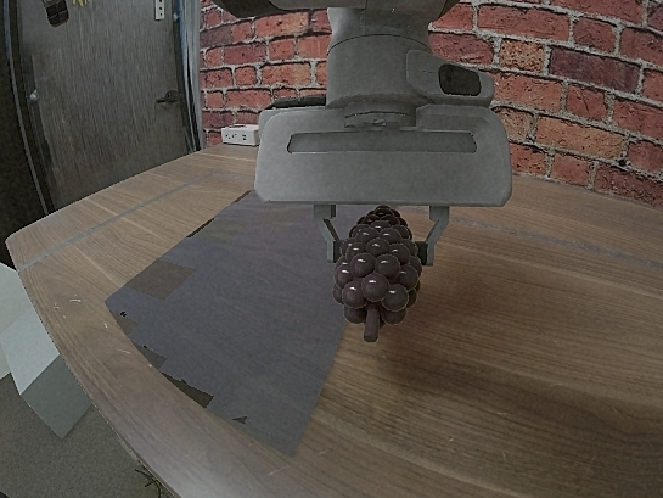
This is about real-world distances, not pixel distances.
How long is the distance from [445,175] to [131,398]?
1.005ft

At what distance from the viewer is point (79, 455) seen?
883mm

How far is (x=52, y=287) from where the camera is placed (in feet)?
1.192

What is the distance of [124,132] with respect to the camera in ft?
5.462

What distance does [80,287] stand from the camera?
1.201 ft

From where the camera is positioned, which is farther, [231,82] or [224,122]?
[224,122]

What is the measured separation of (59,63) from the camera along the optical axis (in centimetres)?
116.4

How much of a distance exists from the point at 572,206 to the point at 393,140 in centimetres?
46.6

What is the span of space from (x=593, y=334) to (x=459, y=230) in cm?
23.4

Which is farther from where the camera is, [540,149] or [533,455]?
[540,149]

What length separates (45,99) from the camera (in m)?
1.177

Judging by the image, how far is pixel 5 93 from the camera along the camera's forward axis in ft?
3.100

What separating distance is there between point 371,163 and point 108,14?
6.546ft

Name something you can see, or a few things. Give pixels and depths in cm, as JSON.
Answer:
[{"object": "white power strip box", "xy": [232, 134], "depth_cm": 91.4}, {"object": "toy grapes", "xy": [389, 262], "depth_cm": 21.2}]

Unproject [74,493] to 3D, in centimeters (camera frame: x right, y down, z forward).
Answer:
(-88.1, 86.8, 74.9)

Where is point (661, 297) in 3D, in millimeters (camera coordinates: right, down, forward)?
(406, 70, 286)

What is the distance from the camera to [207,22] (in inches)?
34.82

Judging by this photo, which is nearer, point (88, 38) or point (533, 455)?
point (533, 455)
